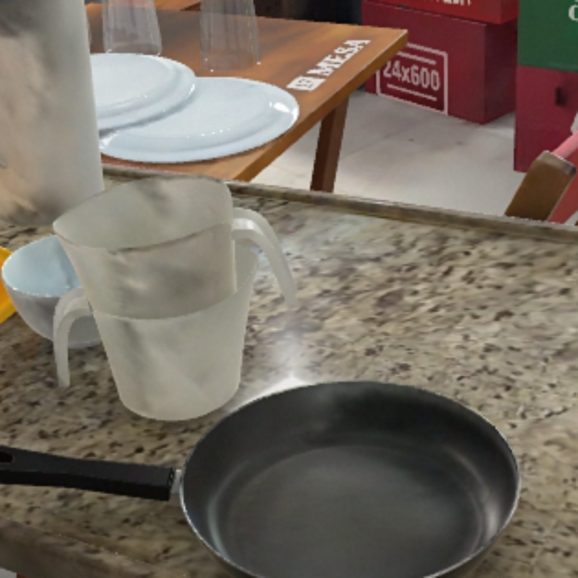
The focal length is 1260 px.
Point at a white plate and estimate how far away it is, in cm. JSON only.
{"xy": [215, 127], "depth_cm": 148.6}
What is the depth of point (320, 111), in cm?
156.0
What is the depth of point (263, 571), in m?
0.845
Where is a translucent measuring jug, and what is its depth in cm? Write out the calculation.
Location: (118, 268)
Edges: (68, 258), (274, 234)
Size in the image = sqrt((274 - 68)^2 + (258 - 234)^2) = 207 px
True size ≈ 16.3 cm
Depth = focal length * true size / size in the image = 1260 * 16.3 / 207 = 99.2 cm
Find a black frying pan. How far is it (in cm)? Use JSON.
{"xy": [274, 487], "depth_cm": 91.9}
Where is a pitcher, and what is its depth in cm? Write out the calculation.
Location: (28, 52)
Edges: (3, 0), (27, 225)
Size in the image = sqrt((27 - 3)^2 + (225 - 0)^2) = 226 px
True size ≈ 24.1 cm
Depth = focal length * true size / size in the image = 1260 * 24.1 / 226 = 134.4 cm
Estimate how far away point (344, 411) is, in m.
0.961
